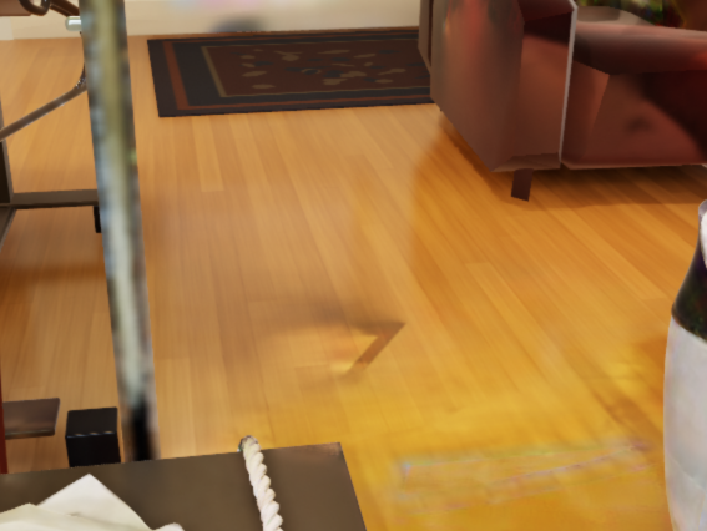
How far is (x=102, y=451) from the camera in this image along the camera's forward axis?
4.195 ft

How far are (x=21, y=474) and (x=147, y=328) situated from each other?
0.12m

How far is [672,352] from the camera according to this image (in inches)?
42.35

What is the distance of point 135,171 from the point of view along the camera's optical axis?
53.0cm

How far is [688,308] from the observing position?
3.452ft

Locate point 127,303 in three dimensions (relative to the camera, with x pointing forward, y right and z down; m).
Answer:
(0.556, -0.132, 0.022)

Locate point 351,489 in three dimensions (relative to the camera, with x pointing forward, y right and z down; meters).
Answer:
(0.574, -0.002, 0.134)

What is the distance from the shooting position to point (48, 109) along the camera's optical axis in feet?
2.01

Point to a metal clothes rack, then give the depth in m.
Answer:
(129, 258), 0.545 m

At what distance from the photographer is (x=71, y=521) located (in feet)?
1.65

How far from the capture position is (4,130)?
565mm

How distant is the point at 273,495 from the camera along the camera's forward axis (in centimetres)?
54.7

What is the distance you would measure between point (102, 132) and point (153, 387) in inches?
6.61
